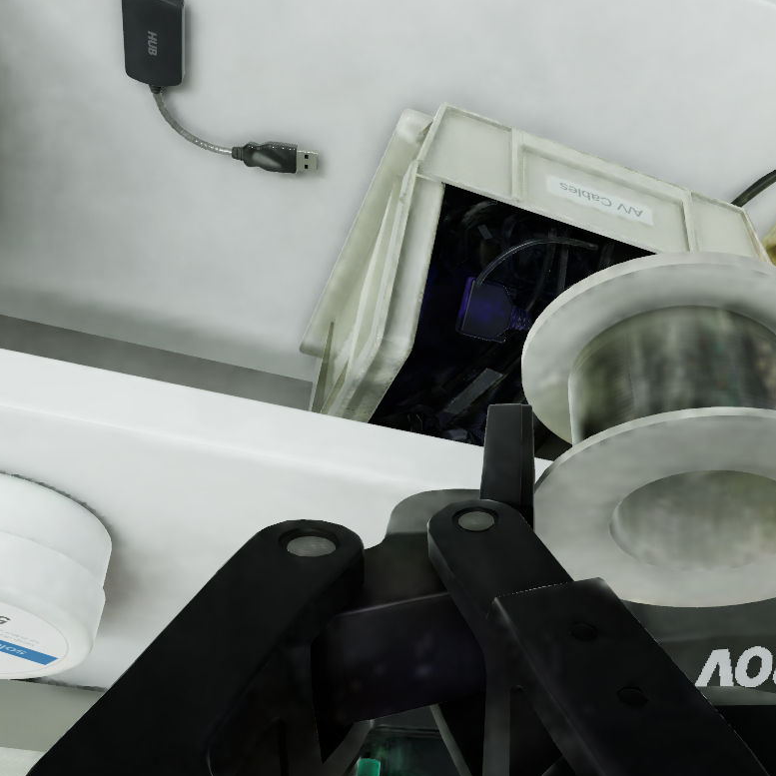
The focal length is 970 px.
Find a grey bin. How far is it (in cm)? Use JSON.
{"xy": [496, 165], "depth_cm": 48.0}
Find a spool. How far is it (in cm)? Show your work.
Position in the image: (636, 506)
Endpoints: (692, 251), (723, 606)
Size in the image = sqrt((723 - 692)**2 + (606 - 251)**2) = 356 px
Actual size ~ 5.9 cm
Distance from the camera = focal length * actual size / size in the image = 970 * 5.9 / 356 = 16.1 cm
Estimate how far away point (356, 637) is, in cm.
10.6
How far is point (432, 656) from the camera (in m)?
0.110
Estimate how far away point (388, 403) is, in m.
0.581
